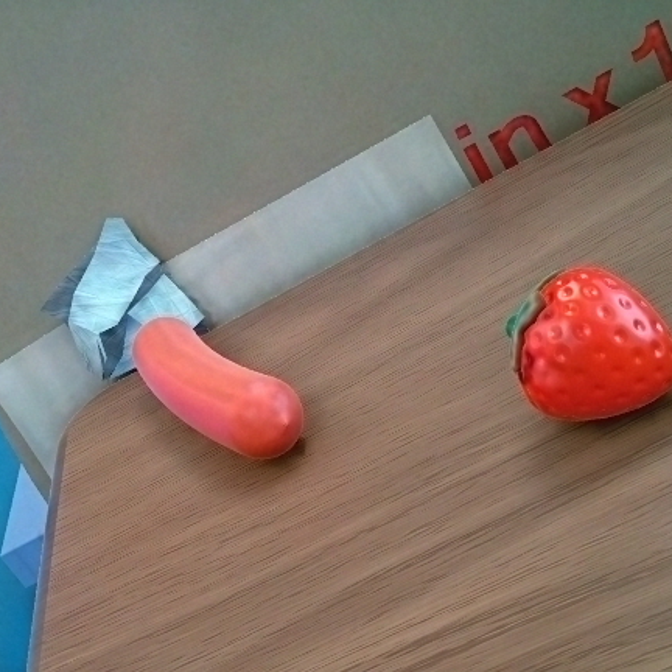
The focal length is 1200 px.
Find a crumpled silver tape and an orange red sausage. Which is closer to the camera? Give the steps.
Crumpled silver tape: at (97, 304), depth ≈ 48.9 cm
Orange red sausage: at (173, 358), depth ≈ 41.8 cm
Depths: 41.8 < 48.9
Closer: orange red sausage
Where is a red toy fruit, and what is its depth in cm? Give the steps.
Pixel: (610, 367)
Edges: (552, 272), (622, 413)
Apparent size = √((622 − 552)² + (413 − 272)²) = 157 px
Real size ≈ 3.9 cm
Depth = focal length × real size / apparent size = 1200 × 3.9 / 157 = 29.8 cm
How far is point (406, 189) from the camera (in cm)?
47.1
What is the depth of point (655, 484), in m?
0.28
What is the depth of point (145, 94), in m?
0.47
